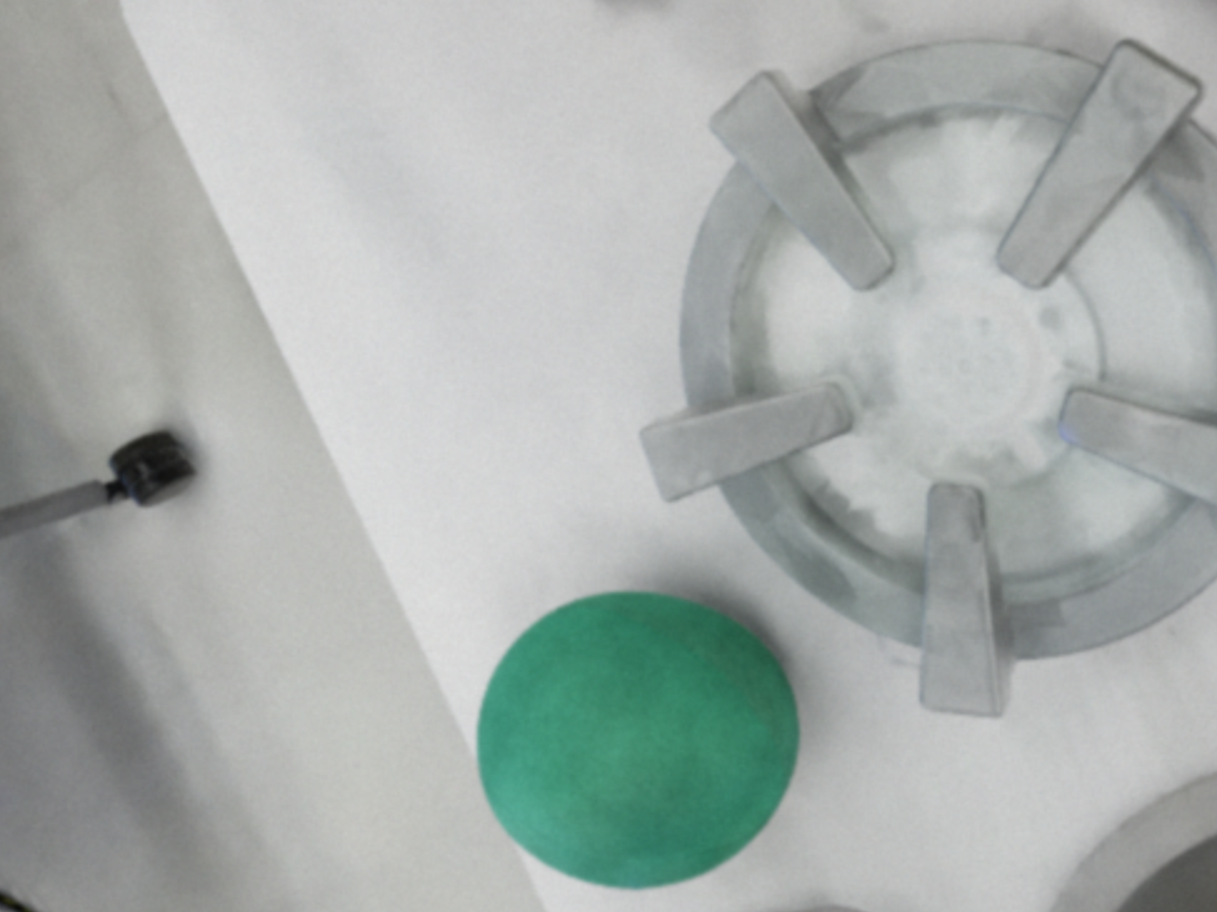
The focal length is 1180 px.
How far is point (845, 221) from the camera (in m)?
0.235
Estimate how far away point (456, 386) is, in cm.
30.7
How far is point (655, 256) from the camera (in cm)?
28.0
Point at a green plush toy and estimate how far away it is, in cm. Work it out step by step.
Location: (710, 733)
Opposite edges: (480, 702), (791, 780)
Span in the image = √((791 - 480)² + (780 - 702)²) = 321 px
Real span ≈ 6.8 cm
Depth = focal length × real span / span in the image = 1180 × 6.8 / 321 = 25.0 cm
